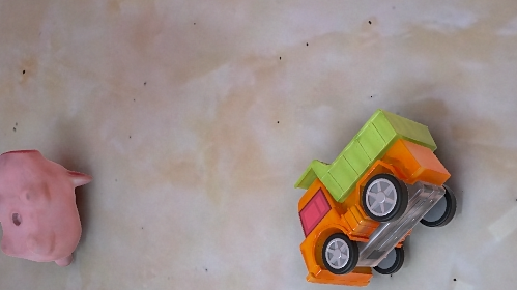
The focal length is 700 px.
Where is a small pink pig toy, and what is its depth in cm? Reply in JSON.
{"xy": [26, 216], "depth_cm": 27.2}
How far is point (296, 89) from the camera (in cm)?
24.0
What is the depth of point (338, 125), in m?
0.231
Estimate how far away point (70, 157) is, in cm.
30.0
